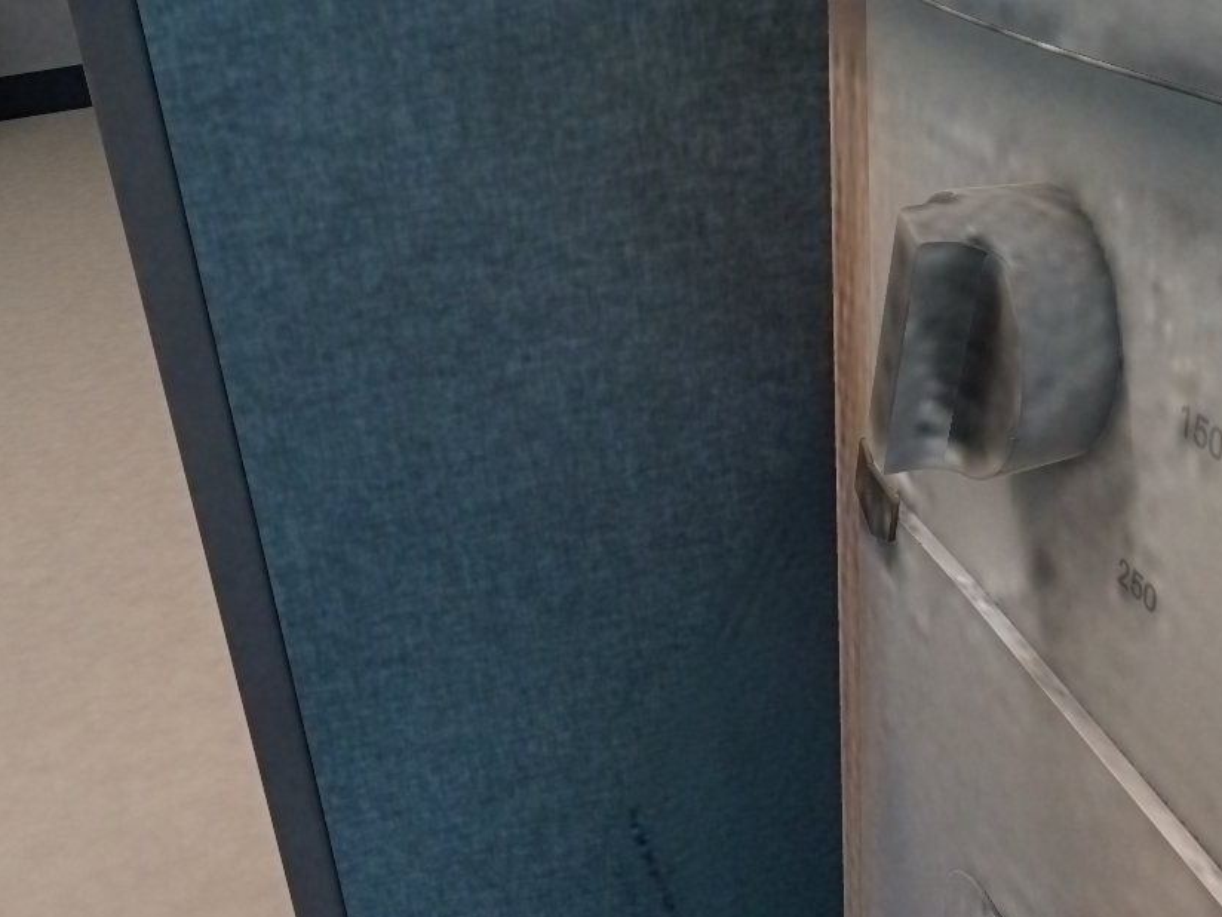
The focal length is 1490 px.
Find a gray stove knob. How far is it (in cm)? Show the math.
Location: (969, 312)
Endpoints: (986, 480), (1005, 184)
Span in the image = √((1005 - 986)² + (480 - 184)²) = 297 px
Real span ≈ 3.8 cm
Distance = focal length · real span / span in the image = 1490 · 3.8 / 297 = 19.1 cm
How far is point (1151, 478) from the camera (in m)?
0.183
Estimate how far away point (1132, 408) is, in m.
0.185
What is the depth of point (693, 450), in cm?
47.0
